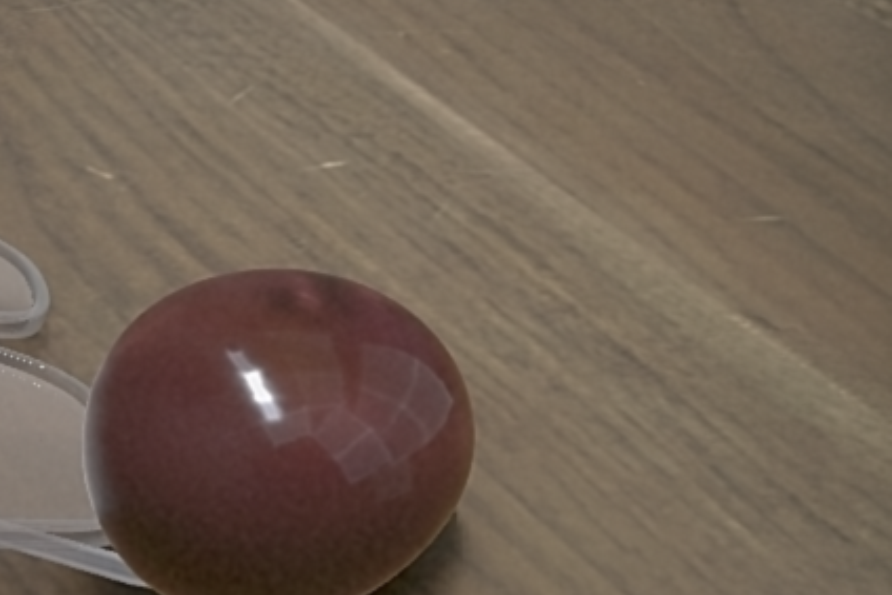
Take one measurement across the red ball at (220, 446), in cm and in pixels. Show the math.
Actual size ≈ 5.8 cm
Endpoints: (82, 446), (474, 446)
Apparent size = 474 − 82 = 392 px
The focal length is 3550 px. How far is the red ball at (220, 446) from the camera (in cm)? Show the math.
Distance from the camera = focal length × actual size / apparent size = 3550 × 5.8 / 392 = 52.5 cm
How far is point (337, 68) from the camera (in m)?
0.70
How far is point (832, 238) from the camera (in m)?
0.60
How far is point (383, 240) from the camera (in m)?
0.63
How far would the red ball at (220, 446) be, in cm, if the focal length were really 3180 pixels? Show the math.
Distance from the camera = focal length × actual size / apparent size = 3180 × 5.8 / 392 = 47.1 cm
